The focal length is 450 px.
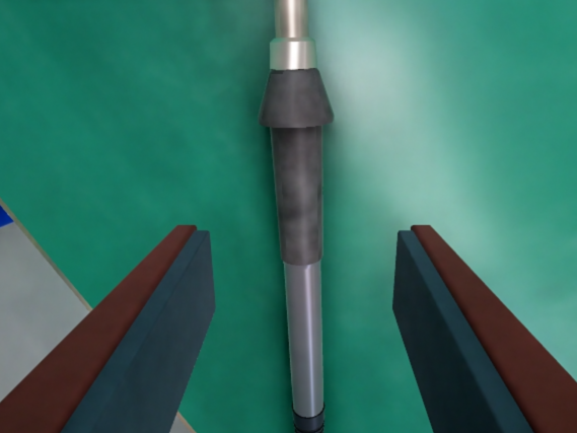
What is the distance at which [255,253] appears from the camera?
0.147 m

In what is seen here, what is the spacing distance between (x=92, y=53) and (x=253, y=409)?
0.434 ft

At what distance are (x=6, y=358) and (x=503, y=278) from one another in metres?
1.224

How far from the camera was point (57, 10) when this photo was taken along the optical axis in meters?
0.125

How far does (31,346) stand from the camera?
106.3 centimetres

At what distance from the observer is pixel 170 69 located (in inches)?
5.08

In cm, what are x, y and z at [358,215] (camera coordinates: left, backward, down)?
(-2.2, -14.1, 0.0)

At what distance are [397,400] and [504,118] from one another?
0.107 meters

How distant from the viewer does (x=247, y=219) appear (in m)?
0.143

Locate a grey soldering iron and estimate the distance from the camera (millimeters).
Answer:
(282, 105), 114 millimeters

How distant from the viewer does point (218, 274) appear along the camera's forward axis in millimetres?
150

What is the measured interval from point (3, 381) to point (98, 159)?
1.217m

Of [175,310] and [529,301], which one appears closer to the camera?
[175,310]

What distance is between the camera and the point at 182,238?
8.9 cm

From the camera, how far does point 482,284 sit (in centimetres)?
6.8

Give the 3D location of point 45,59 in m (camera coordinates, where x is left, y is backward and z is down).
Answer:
(0.069, -0.130, -0.045)

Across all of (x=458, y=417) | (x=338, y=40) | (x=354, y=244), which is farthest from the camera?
(x=354, y=244)
